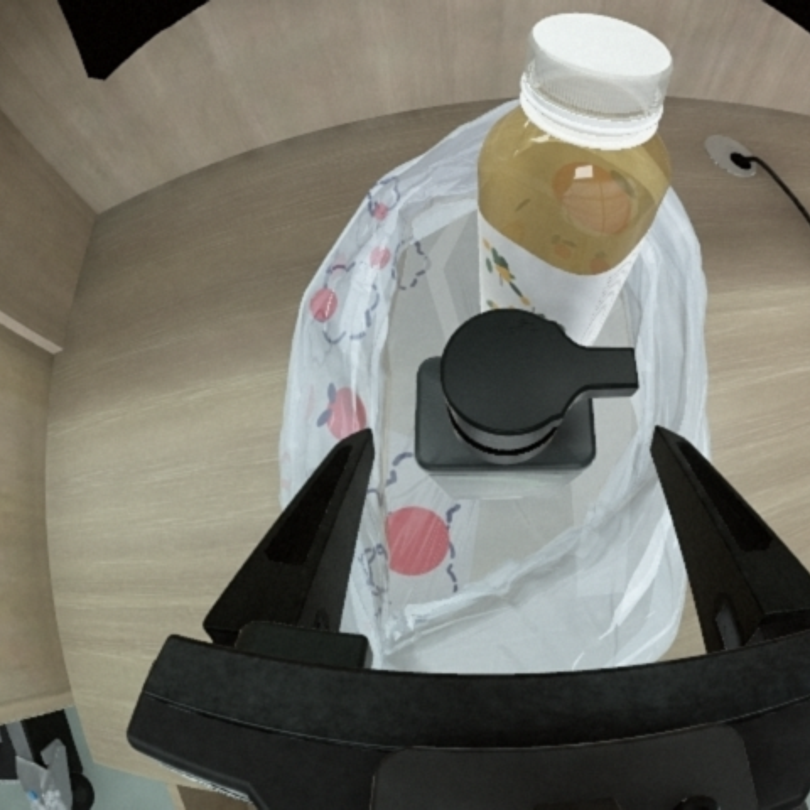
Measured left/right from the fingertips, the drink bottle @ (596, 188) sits 0.02 metres to the right.
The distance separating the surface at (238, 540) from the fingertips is 0.19 metres.
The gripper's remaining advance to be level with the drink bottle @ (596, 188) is 0.03 metres.
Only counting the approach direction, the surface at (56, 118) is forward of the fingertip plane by 0.19 metres.
